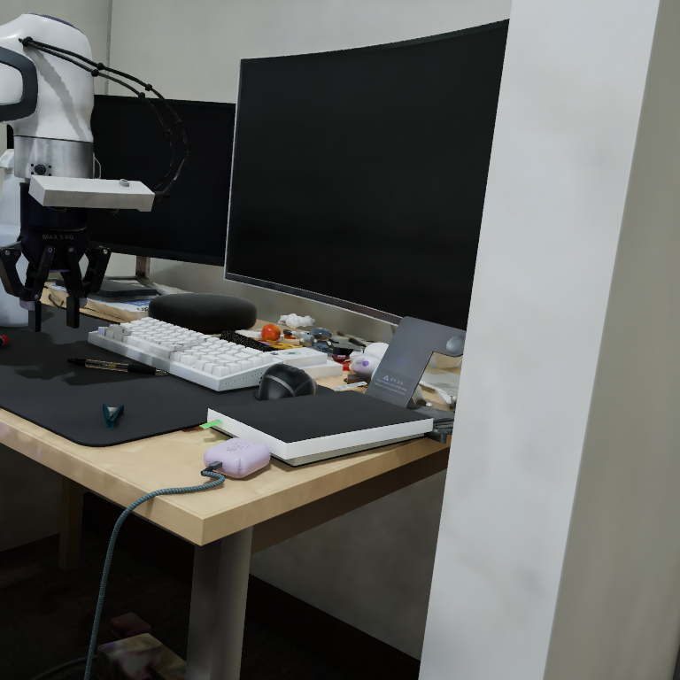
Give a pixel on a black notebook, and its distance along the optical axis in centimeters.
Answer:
[258, 421], 78.0 centimeters

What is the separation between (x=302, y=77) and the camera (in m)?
1.293

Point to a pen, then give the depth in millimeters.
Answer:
(100, 364), 1024 millimeters

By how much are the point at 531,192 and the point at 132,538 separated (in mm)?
1765

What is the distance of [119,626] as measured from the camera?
1.685m

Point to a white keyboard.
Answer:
[193,360]

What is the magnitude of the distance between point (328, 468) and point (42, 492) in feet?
5.202

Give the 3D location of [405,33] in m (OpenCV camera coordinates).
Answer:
(0.128, -0.593, 1.452)

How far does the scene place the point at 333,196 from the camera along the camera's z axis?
1250 mm

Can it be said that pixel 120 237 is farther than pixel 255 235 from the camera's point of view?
Yes

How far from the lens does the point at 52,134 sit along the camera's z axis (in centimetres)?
84.0

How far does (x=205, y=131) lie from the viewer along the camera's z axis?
1446 millimetres

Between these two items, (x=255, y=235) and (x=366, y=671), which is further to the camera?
(x=366, y=671)

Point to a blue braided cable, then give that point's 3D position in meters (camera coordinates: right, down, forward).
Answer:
(214, 464), at (-0.115, 0.114, 0.689)

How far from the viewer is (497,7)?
1.338 m

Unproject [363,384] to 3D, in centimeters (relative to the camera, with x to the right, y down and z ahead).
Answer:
(3.3, 6.3, 106.2)

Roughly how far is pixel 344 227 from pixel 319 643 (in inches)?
38.69

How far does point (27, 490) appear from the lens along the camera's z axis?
2042mm

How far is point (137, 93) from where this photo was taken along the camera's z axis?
83.3 cm

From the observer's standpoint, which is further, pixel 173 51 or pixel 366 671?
pixel 173 51

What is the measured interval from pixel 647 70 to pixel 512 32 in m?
0.116
